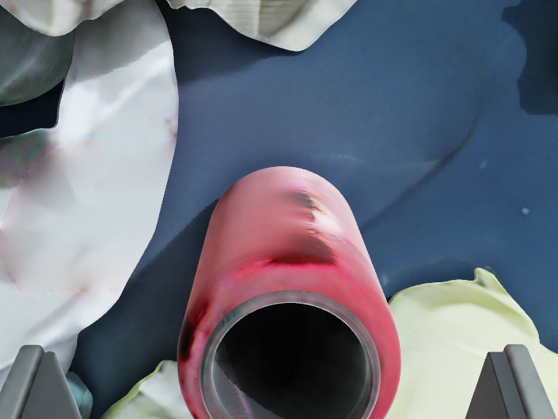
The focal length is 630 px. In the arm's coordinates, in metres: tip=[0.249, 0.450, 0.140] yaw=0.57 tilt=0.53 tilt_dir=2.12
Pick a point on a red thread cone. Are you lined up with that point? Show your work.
Red thread cone: at (305, 280)
Going straight down, the gripper lands at: (276, 245)
Offset right in the image: about 0.006 m
Offset up in the image: about 0.025 m (measured parallel to the ground, though from here the point appears below the landing spot)
Image right, in the arm's axes = (cos(yaw), sin(yaw)) = (cos(0.57), sin(0.57)) = (0.842, 0.540)
Image up, in the arm's axes = (-sin(yaw), cos(yaw)) = (-0.540, 0.842)
Move = offset right * image right + offset up * image up = 0.006 * (0.842, 0.540) + 0.025 * (-0.540, 0.842) = (-0.008, 0.024) m
Goal = tip + move = (0.249, 0.450) + (-0.008, 0.024) = (0.241, 0.474) m
Distance to move = sqrt((-0.008)^2 + 0.024^2) = 0.025 m
Lined up (within 0.02 m)? 0.025 >= 0.02, so no
